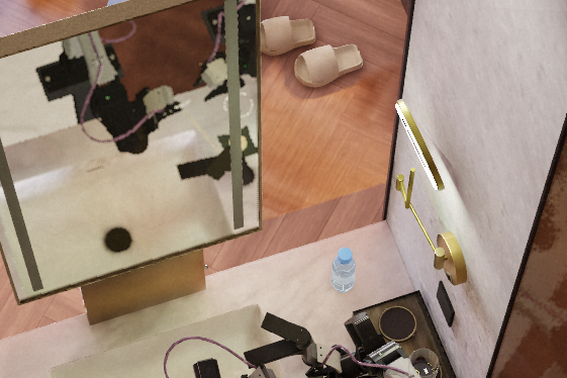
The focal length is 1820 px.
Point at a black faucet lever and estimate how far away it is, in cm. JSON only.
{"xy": [281, 327], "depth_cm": 424.8}
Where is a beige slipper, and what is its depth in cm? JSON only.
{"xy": [298, 33], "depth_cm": 567.9}
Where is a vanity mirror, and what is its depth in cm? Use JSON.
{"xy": [164, 165], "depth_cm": 383.4}
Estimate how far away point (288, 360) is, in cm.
439.7
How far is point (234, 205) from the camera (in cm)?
412.0
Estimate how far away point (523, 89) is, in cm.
310.6
